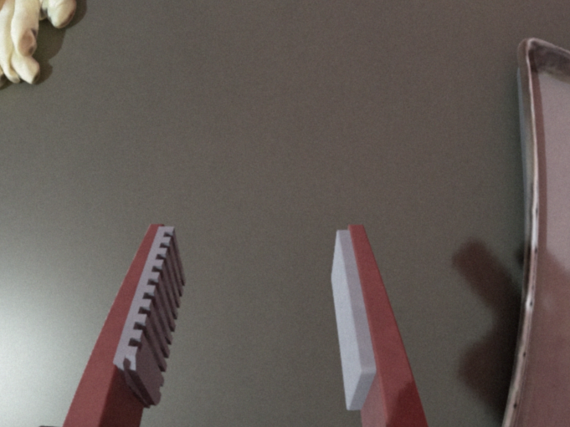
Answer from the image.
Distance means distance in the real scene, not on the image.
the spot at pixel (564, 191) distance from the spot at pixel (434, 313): 16 centimetres.
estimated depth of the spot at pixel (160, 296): 8 centimetres.
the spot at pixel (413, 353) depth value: 23 centimetres.
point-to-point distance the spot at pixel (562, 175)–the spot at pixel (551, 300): 11 centimetres.
